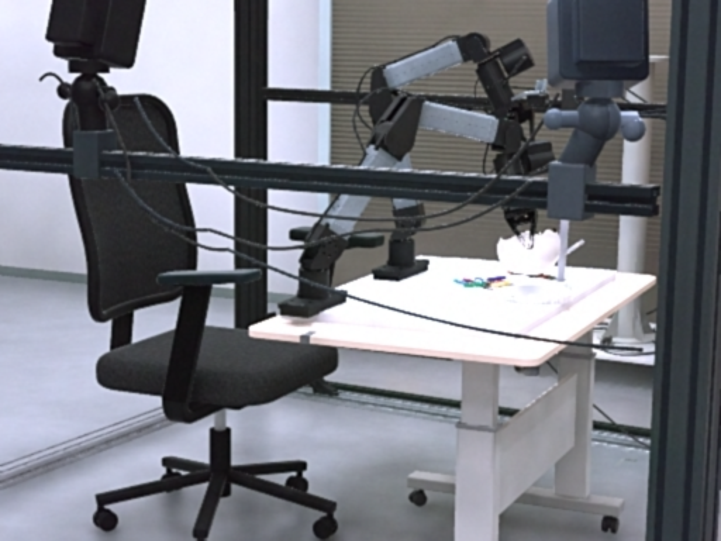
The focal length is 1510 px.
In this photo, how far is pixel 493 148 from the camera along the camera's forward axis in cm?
319.9

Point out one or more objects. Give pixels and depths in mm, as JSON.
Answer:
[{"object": "cream bowl", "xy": [518, 265], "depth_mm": 3168}, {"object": "white peg stand", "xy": [545, 295], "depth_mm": 3182}, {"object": "office chair", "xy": [124, 282], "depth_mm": 3677}, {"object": "key ring", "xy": [479, 281], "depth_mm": 3401}]

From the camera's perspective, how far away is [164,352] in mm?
3547

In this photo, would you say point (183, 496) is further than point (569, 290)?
Yes

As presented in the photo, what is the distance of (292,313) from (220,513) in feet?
3.053

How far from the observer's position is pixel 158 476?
4046 mm

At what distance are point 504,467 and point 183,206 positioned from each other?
118.9 cm

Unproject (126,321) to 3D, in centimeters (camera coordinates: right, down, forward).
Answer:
(-57.8, 12.7, 371.7)

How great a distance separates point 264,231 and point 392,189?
2.716 metres

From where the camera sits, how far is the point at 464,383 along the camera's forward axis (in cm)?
295.2

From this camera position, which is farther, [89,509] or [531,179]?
[89,509]

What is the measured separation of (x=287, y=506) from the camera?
3.817 m

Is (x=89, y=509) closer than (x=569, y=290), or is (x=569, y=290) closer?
(x=569, y=290)

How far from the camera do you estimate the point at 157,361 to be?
3465mm

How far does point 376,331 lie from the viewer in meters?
2.969

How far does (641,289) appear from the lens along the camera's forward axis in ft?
11.463

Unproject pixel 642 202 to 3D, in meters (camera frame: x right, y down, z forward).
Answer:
(0.383, -0.093, 2.044)

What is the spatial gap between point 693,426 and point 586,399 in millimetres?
1600
